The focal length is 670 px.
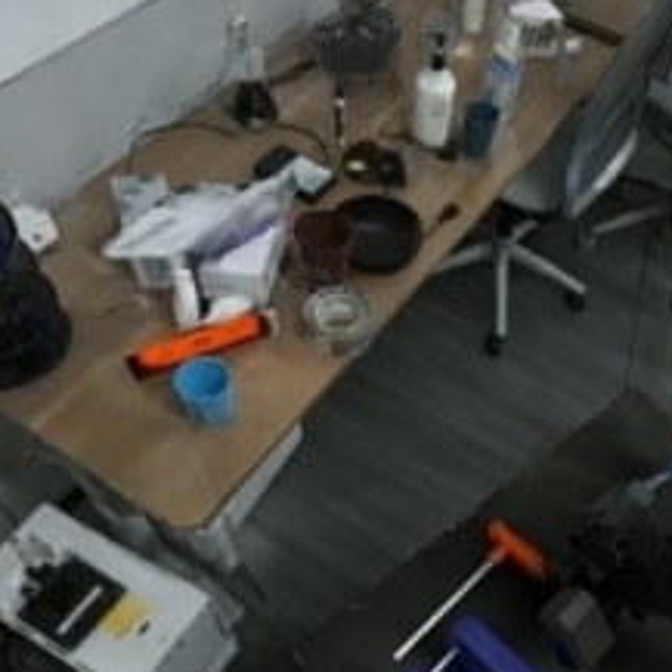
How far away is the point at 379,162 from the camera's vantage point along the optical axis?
1.39 metres

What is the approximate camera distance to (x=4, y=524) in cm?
160.1

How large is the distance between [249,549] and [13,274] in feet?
2.91

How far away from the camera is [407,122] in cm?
152.1

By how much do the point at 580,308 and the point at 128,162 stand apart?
1394mm

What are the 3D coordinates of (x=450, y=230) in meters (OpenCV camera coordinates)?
(0.225, -0.179, 1.312)

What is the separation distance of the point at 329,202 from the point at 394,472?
2.494ft

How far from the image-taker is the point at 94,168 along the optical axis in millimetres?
1431

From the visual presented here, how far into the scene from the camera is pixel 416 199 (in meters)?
1.37

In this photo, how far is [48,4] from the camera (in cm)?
123.9

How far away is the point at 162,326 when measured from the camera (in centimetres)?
115.9

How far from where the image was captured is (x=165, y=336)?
1.15m

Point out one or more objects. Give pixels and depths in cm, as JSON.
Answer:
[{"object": "small blue cup", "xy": [196, 382], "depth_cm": 103.4}]

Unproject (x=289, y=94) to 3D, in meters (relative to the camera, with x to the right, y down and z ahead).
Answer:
(-0.078, -0.470, 1.572)

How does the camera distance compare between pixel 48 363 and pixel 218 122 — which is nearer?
pixel 48 363

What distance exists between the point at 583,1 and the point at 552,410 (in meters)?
1.01
